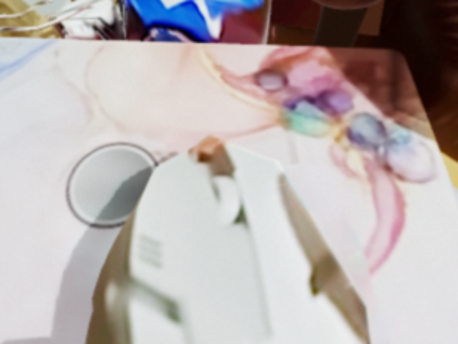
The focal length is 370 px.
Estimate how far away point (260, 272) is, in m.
0.101
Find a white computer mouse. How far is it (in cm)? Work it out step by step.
Position in the image: (240, 275)
Edges: (84, 343), (373, 343)
Size in the image = 373 − 84 = 289 px
True size ≈ 7.6 cm
Distance from the camera = focal length × true size ÷ size in the image = 370 × 7.6 ÷ 289 = 9.7 cm
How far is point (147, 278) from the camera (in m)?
0.099
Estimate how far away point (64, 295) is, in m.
0.154
